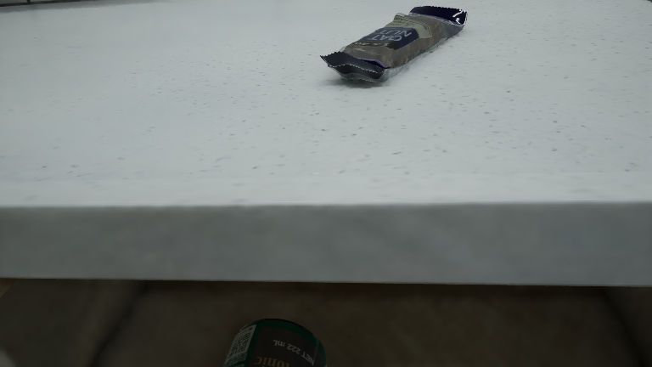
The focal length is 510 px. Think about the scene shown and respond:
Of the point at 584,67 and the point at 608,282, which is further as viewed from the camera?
the point at 584,67

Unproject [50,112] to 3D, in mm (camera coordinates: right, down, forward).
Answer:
(-165, -42, 305)

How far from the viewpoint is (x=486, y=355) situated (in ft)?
1.066

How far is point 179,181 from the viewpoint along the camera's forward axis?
0.210 metres

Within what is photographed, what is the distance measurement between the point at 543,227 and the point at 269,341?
15.7 centimetres

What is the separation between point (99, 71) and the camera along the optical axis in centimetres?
38.5

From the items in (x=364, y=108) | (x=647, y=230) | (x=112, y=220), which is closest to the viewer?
(x=647, y=230)

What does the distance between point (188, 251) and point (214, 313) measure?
192 mm

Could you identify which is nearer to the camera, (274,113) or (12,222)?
(12,222)

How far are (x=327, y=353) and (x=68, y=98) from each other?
0.773 ft

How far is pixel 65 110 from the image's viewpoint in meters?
0.306

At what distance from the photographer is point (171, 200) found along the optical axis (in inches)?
7.71

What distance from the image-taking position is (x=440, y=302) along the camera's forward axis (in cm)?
37.1

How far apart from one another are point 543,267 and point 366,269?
0.065 meters

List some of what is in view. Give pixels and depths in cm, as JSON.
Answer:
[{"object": "wrapped snack bar", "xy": [429, 21], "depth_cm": 36.6}]

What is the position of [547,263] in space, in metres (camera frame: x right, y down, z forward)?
(0.081, 0.029, 0.187)

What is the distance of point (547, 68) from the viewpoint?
0.305 meters

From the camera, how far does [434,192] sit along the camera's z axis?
18.5 cm
